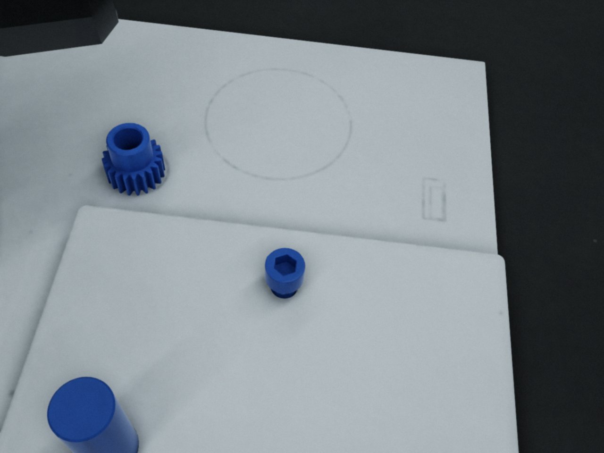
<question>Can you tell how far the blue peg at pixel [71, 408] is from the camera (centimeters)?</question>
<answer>15.9</answer>
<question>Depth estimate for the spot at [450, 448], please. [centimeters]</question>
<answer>19.5</answer>
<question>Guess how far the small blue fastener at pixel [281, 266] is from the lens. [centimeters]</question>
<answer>21.3</answer>
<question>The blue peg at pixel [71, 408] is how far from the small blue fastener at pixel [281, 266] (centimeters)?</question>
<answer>7.9</answer>
